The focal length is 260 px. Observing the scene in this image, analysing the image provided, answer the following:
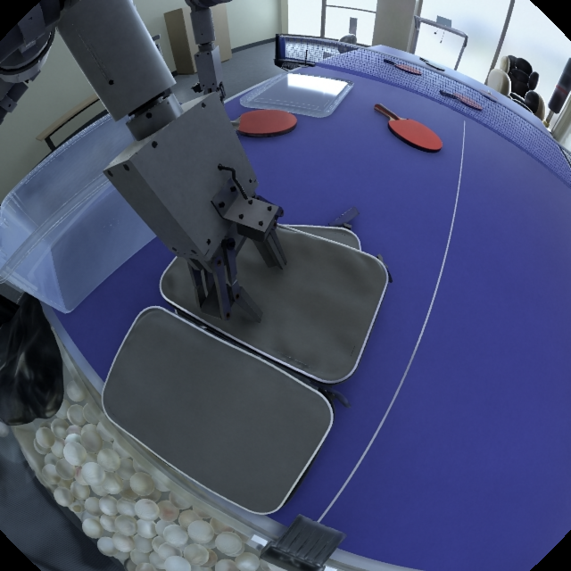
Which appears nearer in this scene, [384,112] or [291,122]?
[291,122]

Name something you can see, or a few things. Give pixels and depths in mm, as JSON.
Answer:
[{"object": "white ball", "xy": [227, 543], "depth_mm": 222}, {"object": "red paddle", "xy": [255, 125], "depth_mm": 575}, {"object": "ping pong net", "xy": [288, 62], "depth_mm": 921}, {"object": "clear plastic box lid", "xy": [328, 92], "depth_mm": 693}, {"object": "grey case", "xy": [194, 401], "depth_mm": 259}]

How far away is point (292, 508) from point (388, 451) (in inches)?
5.64

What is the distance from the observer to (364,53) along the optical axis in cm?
113.6

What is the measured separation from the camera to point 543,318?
33.7 centimetres

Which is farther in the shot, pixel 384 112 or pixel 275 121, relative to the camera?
pixel 384 112

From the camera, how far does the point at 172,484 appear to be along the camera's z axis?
252mm

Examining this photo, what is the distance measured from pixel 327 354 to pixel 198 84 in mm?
639

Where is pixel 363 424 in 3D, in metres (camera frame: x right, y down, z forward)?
(0.100, 0.177, 0.288)

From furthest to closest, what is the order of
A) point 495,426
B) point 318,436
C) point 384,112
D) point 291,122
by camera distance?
point 384,112
point 291,122
point 495,426
point 318,436

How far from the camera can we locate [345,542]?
0.21m

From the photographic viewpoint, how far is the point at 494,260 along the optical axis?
39.8 cm

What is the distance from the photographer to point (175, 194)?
14.3cm

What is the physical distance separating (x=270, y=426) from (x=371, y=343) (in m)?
0.18

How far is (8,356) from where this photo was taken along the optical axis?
0.989ft

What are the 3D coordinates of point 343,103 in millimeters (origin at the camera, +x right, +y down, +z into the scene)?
(189, -591, 679)

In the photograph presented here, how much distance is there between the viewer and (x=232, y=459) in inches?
9.43

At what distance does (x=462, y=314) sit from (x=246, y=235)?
14.34 inches
